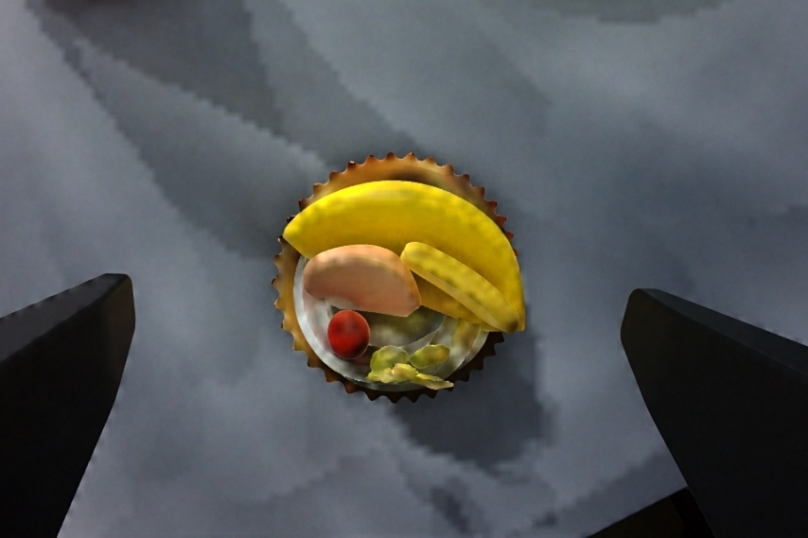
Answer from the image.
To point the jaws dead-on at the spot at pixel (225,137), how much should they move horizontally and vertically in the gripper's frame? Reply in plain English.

Correction is 0.042 metres left and 0.003 metres up.

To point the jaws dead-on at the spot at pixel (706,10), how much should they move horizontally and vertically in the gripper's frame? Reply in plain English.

Correction is 0.117 metres right and 0.039 metres up.

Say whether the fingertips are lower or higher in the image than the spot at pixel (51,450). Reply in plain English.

In the image, the fingertips appear higher than the spot at pixel (51,450).

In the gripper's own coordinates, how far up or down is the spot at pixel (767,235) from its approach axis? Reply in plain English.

The gripper should go 0.029 metres down.

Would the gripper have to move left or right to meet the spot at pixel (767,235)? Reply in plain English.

Right, that's it.

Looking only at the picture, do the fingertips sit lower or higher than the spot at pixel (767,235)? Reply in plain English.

The fingertips are lower in the picture.

